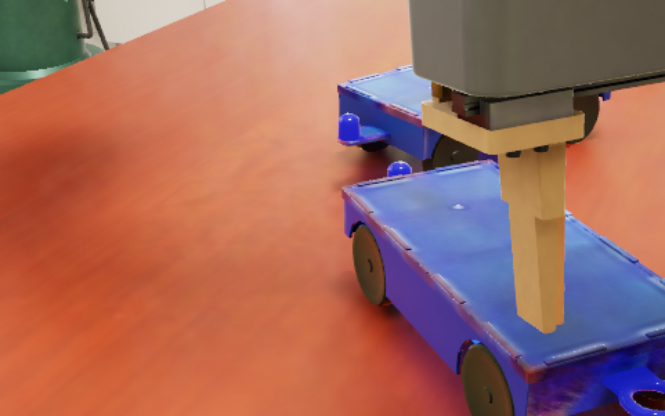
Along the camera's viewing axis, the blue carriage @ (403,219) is 39 cm out.
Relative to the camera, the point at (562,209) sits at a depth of 25 cm.
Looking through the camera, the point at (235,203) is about 51 cm away.
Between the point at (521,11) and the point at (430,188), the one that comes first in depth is the point at (521,11).
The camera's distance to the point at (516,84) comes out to 22 cm.
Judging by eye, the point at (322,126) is 61 cm from the camera.
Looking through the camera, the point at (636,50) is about 23 cm away.
